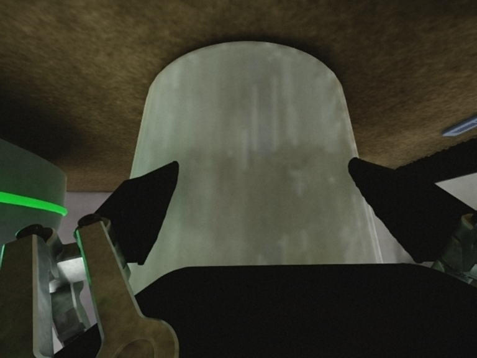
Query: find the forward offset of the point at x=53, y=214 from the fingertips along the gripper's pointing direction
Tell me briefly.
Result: Something like 11.6 centimeters.
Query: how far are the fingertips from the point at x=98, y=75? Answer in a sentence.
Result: I estimate 17.8 centimeters.
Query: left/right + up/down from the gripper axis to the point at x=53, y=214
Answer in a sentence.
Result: The in-plane displacement from the gripper axis to the point at x=53, y=214 amounts to 26.6 centimeters to the left and 13.0 centimeters down.
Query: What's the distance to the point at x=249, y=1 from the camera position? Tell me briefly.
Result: Looks like 13.7 centimeters.
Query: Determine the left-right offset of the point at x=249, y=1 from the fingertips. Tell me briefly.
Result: Roughly 0.7 centimeters to the left for the point at x=249, y=1.
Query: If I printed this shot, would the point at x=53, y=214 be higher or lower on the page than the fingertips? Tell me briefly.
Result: The point at x=53, y=214 is lower in the shot.
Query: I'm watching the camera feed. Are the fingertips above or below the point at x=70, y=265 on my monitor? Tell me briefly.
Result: In the picture, the fingertips are above the point at x=70, y=265.
